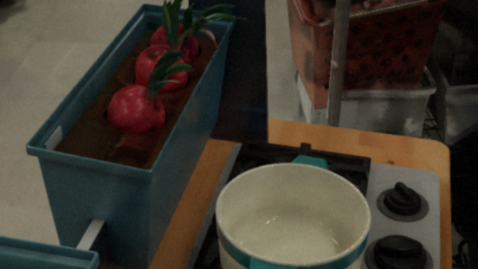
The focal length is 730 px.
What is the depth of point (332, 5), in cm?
145.0
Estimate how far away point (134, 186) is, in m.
0.54
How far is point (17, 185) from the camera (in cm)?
169.9
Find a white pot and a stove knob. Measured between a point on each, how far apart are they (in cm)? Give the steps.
White pot: pixel (284, 242), depth ≈ 63.5 cm
Stove knob: pixel (411, 206), depth ≈ 69.7 cm
Offset in the image plane ≈ 13.0 cm
Depth offset = 69.7 − 63.5 = 6.2 cm
Total distance = √(offset in the image plane² + depth offset²) = √(13.0² + 6.2²) = 14.4 cm
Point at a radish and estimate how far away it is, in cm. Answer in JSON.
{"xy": [138, 117], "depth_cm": 58.6}
